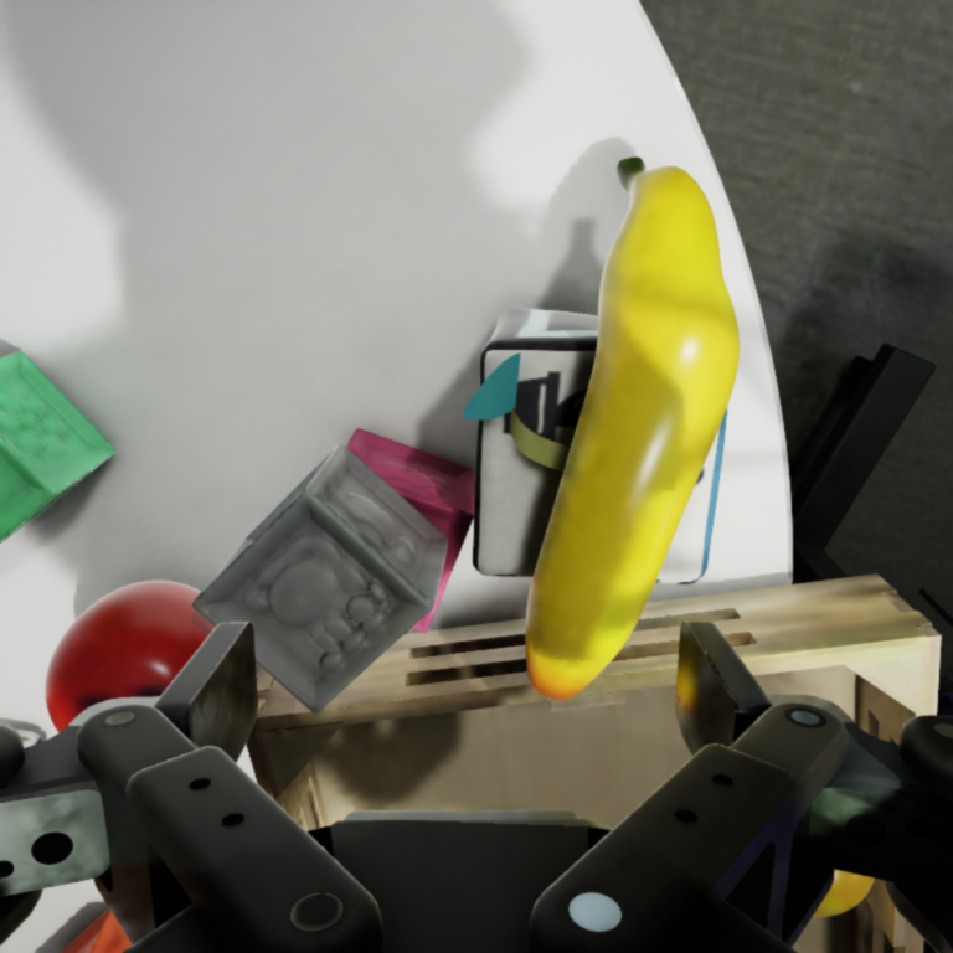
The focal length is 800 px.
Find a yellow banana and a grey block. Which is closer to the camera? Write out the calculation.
Yellow banana: at (673, 304), depth ≈ 21.8 cm
Grey block: at (344, 609), depth ≈ 24.7 cm
Compare the depths: 21.8 < 24.7
Closer: yellow banana
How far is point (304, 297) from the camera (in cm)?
31.9
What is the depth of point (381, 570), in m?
0.240
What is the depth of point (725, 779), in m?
0.095
